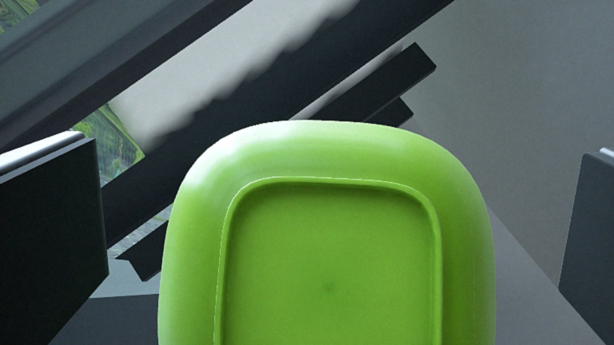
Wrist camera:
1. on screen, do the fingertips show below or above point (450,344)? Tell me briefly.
In the picture, the fingertips are above point (450,344).
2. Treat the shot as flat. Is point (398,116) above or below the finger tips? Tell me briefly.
In the shot, point (398,116) is above the finger tips.
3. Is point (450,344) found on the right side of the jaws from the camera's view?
yep
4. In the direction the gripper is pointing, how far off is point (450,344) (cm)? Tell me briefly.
0.6cm from the fingertips.
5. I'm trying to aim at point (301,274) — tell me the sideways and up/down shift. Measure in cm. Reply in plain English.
0.7cm to the left and 1.8cm down to line up with point (301,274).
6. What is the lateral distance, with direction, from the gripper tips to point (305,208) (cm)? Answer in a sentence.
I'd say 0.7cm to the left.
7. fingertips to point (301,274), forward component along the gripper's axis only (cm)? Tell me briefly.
Close to 1.1cm.
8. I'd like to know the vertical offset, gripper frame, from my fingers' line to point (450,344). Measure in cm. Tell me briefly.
Around 3.2cm down, I think.
